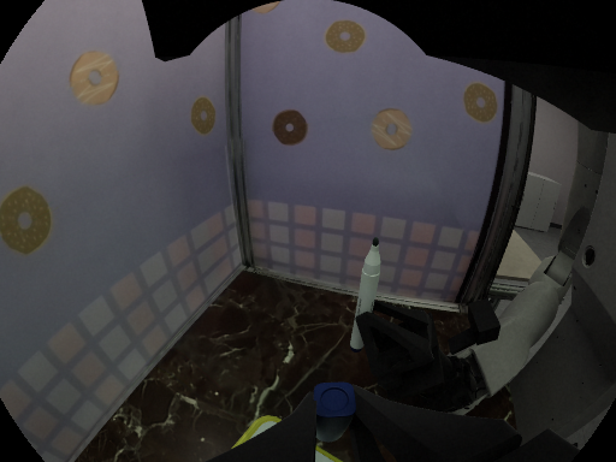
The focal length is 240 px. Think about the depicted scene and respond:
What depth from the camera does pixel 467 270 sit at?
0.55 meters

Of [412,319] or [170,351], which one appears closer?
[412,319]

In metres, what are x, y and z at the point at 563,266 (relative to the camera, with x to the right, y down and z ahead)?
(0.584, 0.081, 0.323)

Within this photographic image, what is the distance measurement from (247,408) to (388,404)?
0.38m

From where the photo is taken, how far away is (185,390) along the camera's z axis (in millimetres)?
331

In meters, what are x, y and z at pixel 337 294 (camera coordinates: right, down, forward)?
(0.074, 0.160, 0.592)

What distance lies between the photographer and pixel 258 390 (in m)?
0.35

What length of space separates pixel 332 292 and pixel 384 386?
391 millimetres

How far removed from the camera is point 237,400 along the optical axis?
33.0 centimetres

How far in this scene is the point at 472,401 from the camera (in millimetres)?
213

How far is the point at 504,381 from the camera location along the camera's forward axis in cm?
21.7

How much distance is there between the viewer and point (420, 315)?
0.23 metres

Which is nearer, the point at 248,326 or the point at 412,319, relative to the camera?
the point at 412,319

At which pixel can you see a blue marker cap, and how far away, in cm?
[329, 395], 7.8 cm

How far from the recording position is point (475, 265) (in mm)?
536

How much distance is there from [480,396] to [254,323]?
1.511 ft

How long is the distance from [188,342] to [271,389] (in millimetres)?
210

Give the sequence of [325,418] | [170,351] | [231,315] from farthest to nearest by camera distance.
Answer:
[231,315] > [170,351] > [325,418]
